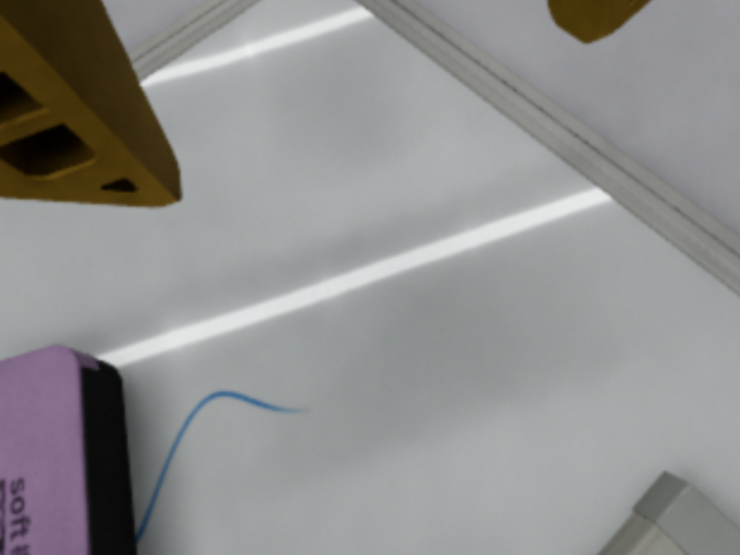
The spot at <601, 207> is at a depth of 18.1 cm.
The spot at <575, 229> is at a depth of 17.9 cm.
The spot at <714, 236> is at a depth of 17.4 cm.
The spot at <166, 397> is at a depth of 16.6 cm.
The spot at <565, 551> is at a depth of 15.2 cm.
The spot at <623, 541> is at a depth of 14.8 cm.
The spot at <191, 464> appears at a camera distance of 16.0 cm.
